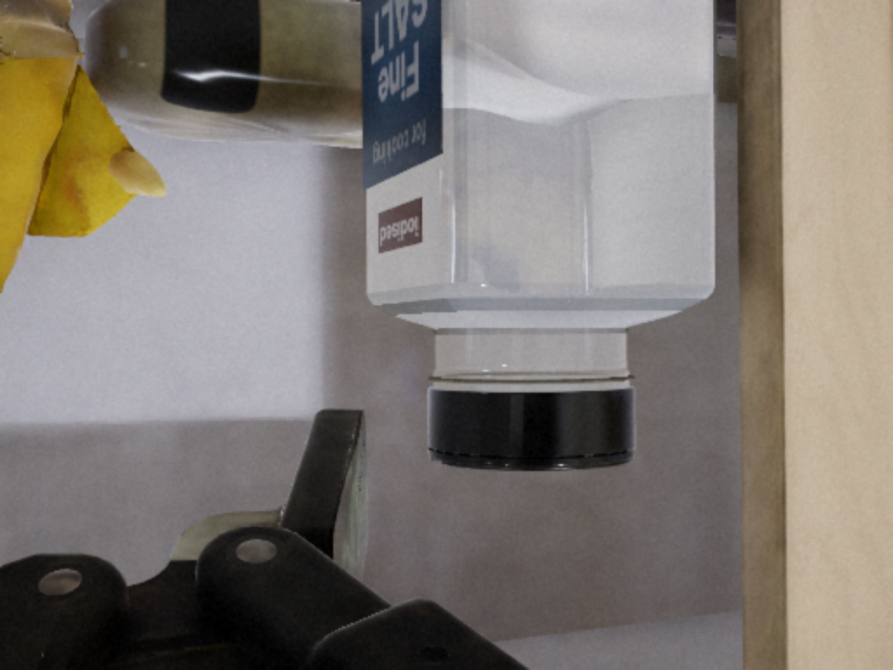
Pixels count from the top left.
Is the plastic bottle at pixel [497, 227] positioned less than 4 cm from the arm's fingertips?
No.
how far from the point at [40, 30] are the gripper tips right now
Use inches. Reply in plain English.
Measured from the fingertips, the point at [40, 30] is 10 in away.
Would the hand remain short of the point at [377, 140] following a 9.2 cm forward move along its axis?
Yes.
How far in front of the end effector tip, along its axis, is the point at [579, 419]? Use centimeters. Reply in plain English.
The axial distance from the jaws to the point at [579, 419] is 9 cm.
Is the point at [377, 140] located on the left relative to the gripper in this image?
Yes.
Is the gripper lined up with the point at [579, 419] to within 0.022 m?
No.
